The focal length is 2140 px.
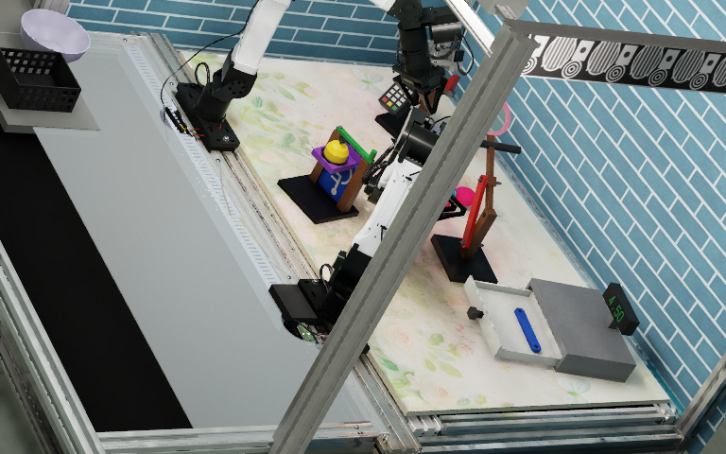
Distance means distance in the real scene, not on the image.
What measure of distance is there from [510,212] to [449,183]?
1317 mm

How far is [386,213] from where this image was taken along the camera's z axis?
4.006 metres

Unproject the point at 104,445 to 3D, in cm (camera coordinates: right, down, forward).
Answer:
(-43.1, 36.3, 356.2)

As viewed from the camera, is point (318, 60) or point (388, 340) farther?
point (318, 60)

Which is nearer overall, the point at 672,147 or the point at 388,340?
the point at 388,340

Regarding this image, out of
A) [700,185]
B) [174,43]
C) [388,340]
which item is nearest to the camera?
[388,340]

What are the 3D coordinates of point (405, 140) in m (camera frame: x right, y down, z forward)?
(0.078, -0.161, 3.980)

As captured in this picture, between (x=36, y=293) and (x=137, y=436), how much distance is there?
1.322ft

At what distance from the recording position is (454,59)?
14.579 feet

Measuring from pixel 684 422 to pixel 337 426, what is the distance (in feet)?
2.862

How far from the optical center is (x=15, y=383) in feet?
14.877

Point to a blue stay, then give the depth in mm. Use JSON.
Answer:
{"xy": [529, 330], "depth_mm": 4342}

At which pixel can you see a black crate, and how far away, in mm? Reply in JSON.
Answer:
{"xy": [59, 97], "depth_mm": 4241}

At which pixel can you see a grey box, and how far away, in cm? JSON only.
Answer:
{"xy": [582, 329], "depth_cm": 436.8}

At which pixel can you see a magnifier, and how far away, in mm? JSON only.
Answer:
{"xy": [445, 249], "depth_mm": 4449}

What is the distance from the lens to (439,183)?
3393 millimetres

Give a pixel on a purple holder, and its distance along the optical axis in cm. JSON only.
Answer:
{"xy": [353, 156], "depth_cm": 436.8}

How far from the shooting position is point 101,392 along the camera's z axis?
12.245 feet

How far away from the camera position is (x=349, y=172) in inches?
172.50

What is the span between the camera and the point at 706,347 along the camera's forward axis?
14.387ft

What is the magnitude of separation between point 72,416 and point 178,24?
134.2 cm

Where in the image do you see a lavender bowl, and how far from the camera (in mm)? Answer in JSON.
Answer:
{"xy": [35, 37], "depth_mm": 4433}

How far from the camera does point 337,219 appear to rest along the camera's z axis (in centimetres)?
439.2
